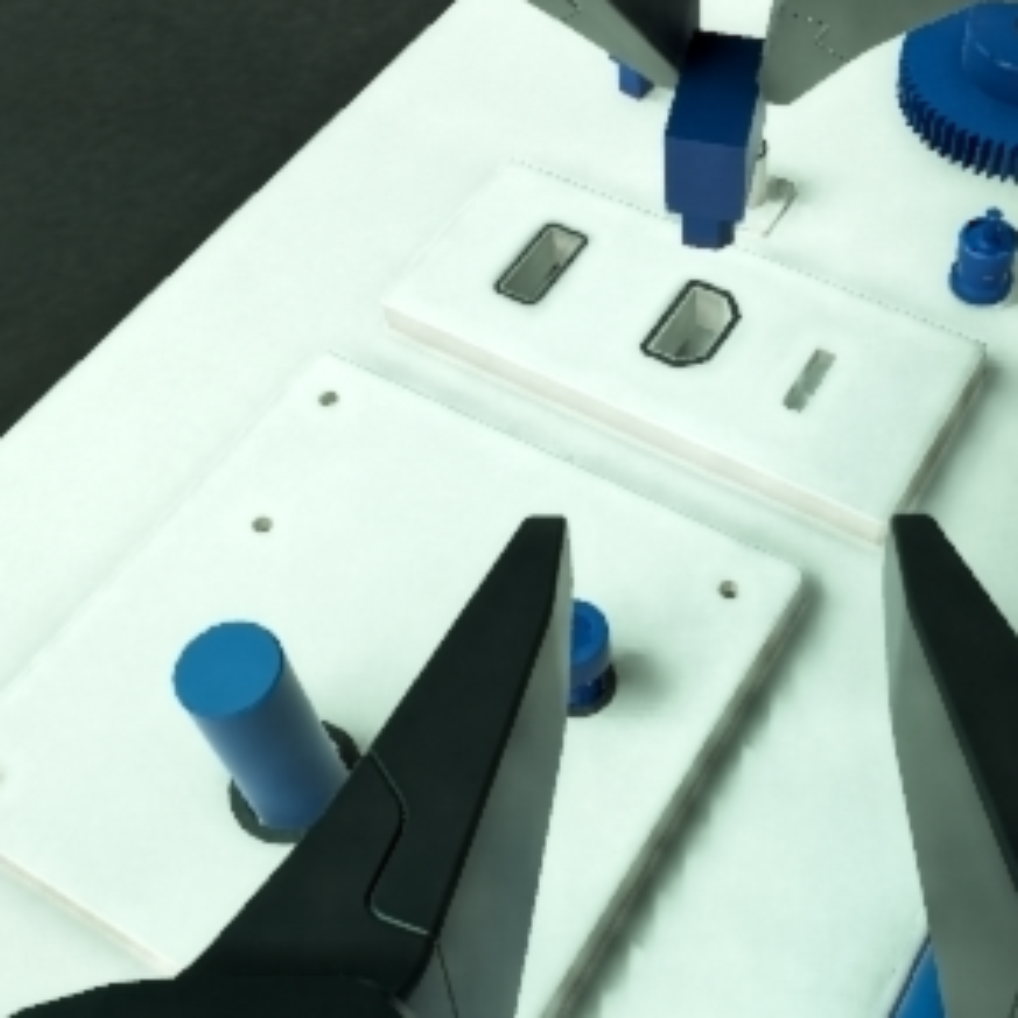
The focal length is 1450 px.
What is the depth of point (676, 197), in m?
0.211
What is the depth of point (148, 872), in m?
0.231
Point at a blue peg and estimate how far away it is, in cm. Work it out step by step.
Position in the image: (285, 725)
Edge pixels: (217, 755), (307, 695)
Span in pixels = sqrt((307 - 217)^2 + (755 - 695)^2) = 108 px
True span ≈ 1.5 cm
Distance from the camera = focal length * true span / span in pixels = 1450 * 1.5 / 108 = 20.1 cm
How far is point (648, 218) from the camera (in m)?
0.316
